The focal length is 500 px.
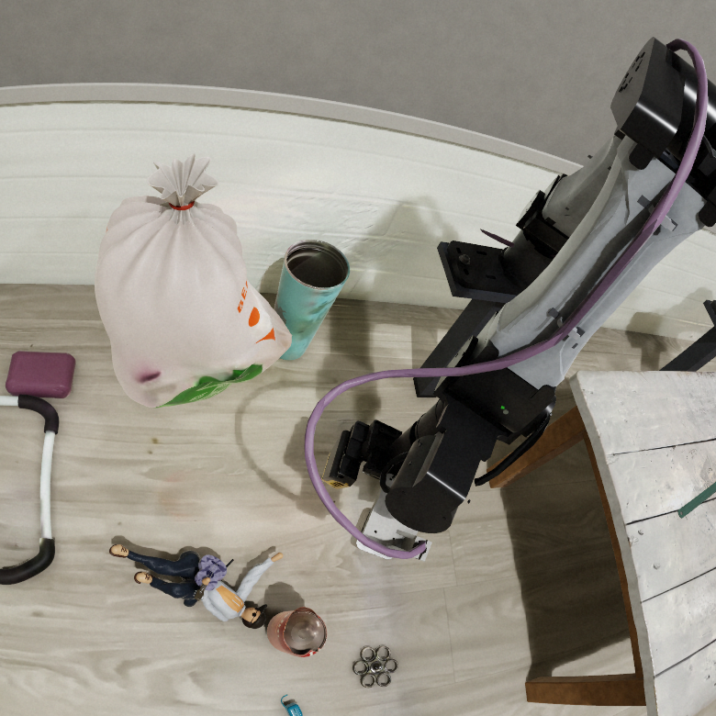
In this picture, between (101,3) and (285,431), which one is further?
(285,431)

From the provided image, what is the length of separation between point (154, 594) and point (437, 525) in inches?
16.60

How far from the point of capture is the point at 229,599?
1.826 ft

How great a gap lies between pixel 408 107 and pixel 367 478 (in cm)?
54.0

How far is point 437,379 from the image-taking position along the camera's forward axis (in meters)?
0.804

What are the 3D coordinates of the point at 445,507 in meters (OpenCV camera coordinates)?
(0.067, 0.110, 0.355)

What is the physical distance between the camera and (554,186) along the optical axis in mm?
491

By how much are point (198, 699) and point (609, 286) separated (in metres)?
0.639

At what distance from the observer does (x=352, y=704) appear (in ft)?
1.842

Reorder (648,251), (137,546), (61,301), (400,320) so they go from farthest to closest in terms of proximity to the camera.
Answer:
(400,320) → (61,301) → (137,546) → (648,251)

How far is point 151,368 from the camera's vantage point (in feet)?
1.952

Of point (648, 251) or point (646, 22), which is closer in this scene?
point (648, 251)

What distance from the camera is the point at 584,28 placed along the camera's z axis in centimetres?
49.7

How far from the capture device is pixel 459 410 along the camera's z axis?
39.6cm

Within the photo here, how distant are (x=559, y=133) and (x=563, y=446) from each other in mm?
454

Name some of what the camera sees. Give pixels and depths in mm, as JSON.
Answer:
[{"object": "teal tumbler", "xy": [328, 283], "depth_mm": 741}, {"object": "purple rounded block", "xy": [28, 375], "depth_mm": 626}]

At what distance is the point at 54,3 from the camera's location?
37.3 cm

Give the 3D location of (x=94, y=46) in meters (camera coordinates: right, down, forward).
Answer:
(-0.291, -0.366, 0.435)
